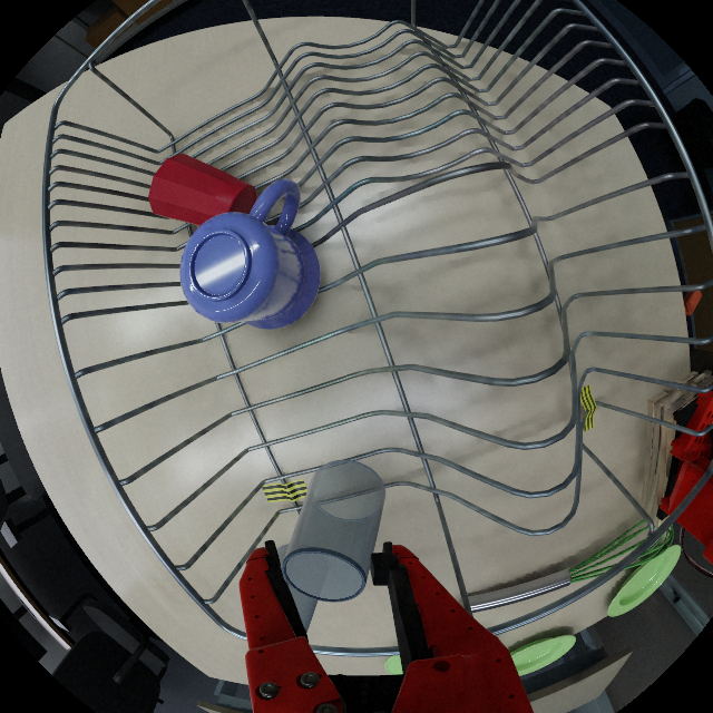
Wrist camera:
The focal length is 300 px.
Q: Are the camera and the metal dish rack at (555, 368) separated by more than 7.2 inches? True or false?
A: False.
Q: What's the camera's distance to the whisk at (527, 587)? Roughly is fine.
A: 7 inches.
Q: Depth comparison between the purple mug at (237, 286) and the green plate at (529, 652): which is farther?
A: The green plate.
Q: how far apart the whisk at (527, 587) and the metal dish rack at (555, 368)
Roughly is fine.
A: 9 inches.
Q: Who's closer to the camera, the clear grey cup at (331, 514) or the spot at pixel (207, 95)?
A: The clear grey cup at (331, 514).
Q: I need the actual distance from the purple mug at (237, 286) to the green plate at (529, 652), not the on-screen one. Roughly is fine.
A: 20 inches.
